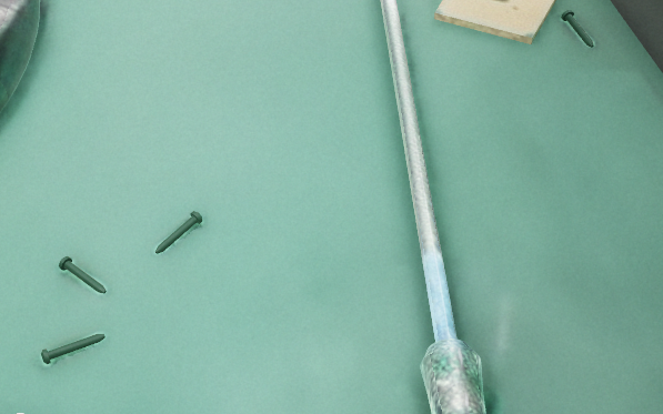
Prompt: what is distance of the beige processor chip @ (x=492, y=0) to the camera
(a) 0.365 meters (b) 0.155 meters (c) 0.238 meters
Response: (a)

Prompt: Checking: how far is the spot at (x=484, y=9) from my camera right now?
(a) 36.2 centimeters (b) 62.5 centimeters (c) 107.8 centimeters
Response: (a)

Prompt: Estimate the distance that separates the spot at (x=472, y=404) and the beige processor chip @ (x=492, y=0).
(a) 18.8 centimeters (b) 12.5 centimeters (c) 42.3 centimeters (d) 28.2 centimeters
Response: (a)

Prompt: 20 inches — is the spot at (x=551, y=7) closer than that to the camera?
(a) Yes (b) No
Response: (a)

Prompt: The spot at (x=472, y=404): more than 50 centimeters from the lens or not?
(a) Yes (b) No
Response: (b)

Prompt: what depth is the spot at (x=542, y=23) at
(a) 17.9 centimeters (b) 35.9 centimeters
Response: (b)

